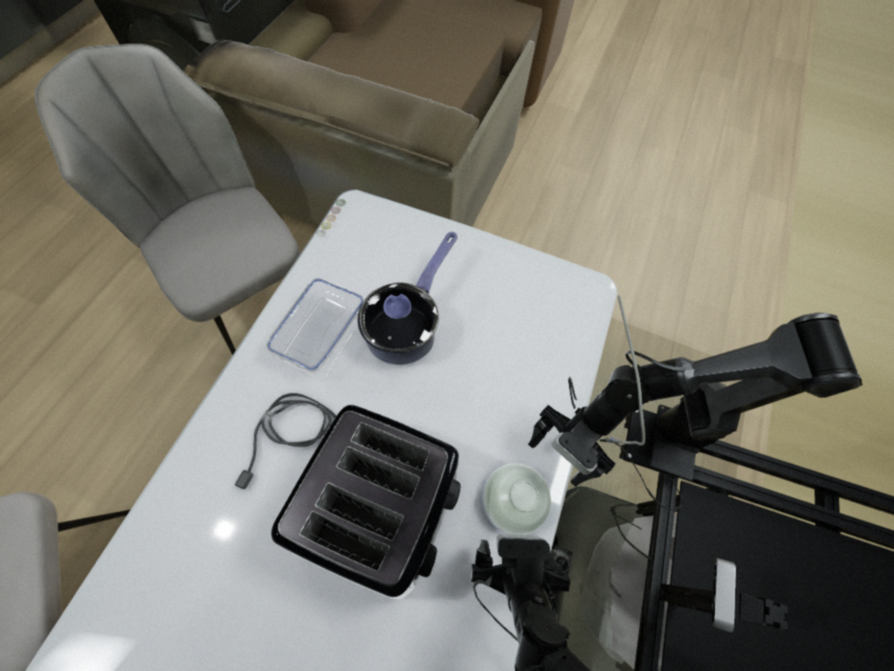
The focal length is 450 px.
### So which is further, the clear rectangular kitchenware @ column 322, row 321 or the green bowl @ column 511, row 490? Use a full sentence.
Of the clear rectangular kitchenware @ column 322, row 321 and the green bowl @ column 511, row 490, the camera is farther from the clear rectangular kitchenware.

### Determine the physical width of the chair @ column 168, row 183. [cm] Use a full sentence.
Side to side, the width of the chair @ column 168, row 183 is about 46.0 cm.

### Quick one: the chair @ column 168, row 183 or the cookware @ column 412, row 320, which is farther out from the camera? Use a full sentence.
Of the pair the cookware @ column 412, row 320 and the chair @ column 168, row 183, the one farther out is the chair.

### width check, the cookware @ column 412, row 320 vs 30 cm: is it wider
No

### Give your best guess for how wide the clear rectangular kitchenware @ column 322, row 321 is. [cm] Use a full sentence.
The width across the clear rectangular kitchenware @ column 322, row 321 works out to 13.7 cm.

